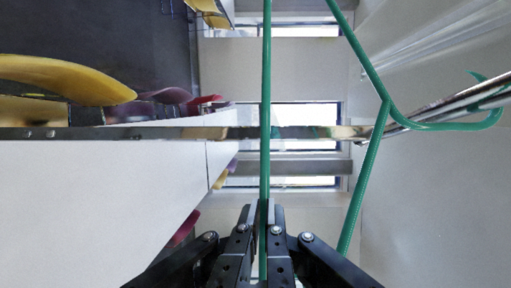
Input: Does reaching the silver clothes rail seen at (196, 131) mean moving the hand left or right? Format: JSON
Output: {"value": "left"}
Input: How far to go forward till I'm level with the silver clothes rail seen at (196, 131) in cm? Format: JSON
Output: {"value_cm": 16.5}
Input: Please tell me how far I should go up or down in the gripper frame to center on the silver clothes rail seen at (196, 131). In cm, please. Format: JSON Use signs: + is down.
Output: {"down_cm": -4.2}
